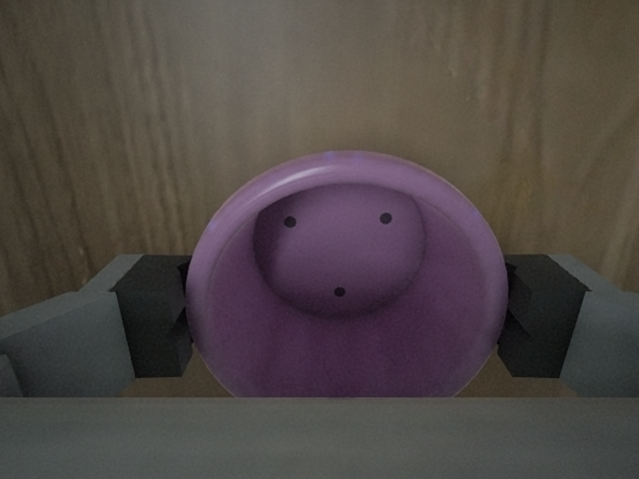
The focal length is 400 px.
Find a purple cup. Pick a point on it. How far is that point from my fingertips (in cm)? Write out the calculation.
Where the fingertips would meet: at (342, 282), depth ≈ 8.4 cm
Purple cup: at (352, 294), depth ≈ 10.9 cm
Ahead = object depth − fingertip depth = 10.9 − 8.4 = 2.5 cm
Right of the fingertips ≈ 0.4 cm
Down from the fingertips ≈ 0.6 cm
Total distance = √(ahead² + right² + down²) = √(2.5² + 0.4² + 0.6²) = 2.6 cm
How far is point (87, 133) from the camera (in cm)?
11.5
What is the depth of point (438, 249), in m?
0.09
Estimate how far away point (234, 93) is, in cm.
11.1
